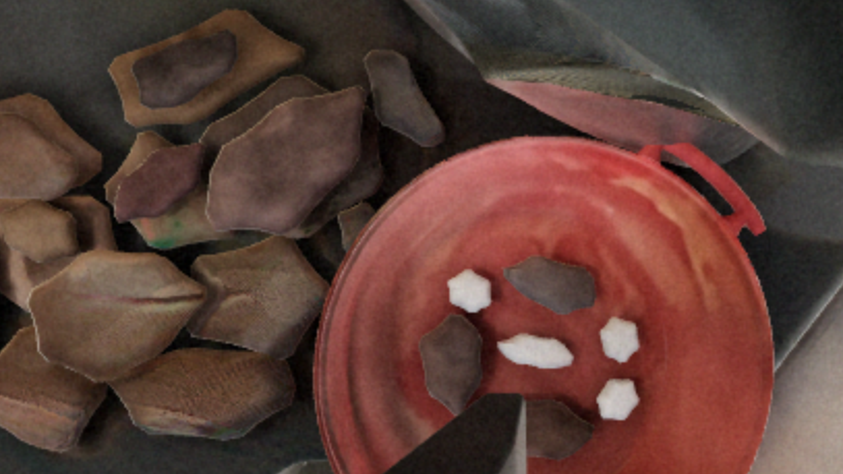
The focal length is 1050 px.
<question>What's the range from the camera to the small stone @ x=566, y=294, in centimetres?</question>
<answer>34.9</answer>
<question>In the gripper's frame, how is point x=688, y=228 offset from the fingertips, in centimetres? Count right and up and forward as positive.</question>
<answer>[2.4, -5.3, 22.7]</answer>
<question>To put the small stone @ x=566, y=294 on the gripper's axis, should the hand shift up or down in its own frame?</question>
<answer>down</answer>
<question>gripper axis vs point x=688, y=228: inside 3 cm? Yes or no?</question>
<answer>No</answer>
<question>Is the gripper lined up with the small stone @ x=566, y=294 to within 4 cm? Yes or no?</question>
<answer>No</answer>
